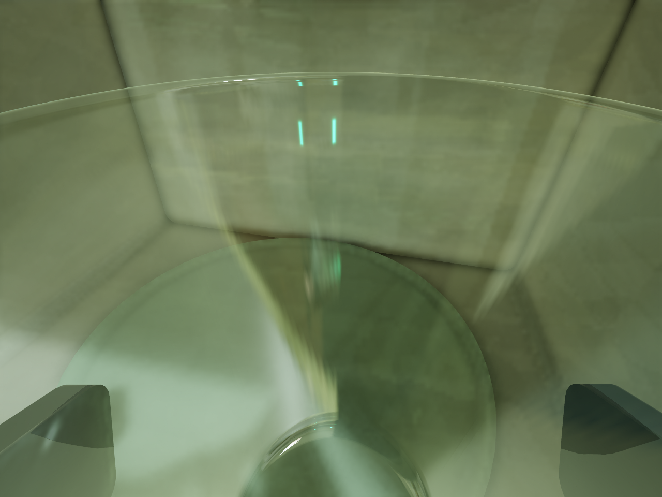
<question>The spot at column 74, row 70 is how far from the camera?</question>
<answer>207 millimetres</answer>
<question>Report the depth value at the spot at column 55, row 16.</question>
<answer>191 millimetres</answer>
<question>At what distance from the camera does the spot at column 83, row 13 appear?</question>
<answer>207 millimetres</answer>
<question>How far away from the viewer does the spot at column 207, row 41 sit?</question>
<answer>216 millimetres</answer>
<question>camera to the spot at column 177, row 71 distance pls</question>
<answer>232 millimetres</answer>
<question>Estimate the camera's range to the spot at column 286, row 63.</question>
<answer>213 millimetres</answer>
